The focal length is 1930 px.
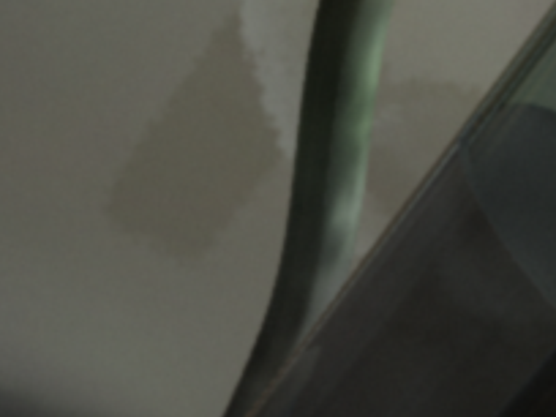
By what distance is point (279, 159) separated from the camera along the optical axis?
0.629 meters

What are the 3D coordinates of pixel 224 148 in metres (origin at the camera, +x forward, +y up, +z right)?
(0.615, 0.019, -0.017)

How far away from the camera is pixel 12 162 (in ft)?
1.801

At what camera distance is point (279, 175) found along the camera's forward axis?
24.48 inches

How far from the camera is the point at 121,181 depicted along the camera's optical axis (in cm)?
57.1

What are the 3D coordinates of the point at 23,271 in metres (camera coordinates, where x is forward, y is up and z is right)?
(0.517, -0.017, -0.067)

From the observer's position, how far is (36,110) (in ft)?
1.881

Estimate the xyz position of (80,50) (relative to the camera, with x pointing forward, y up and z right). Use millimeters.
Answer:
(610, 49, -62)

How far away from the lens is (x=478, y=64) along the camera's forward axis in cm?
76.5

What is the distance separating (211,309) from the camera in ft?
1.806

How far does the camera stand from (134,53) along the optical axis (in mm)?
627

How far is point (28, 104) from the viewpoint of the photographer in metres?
0.573
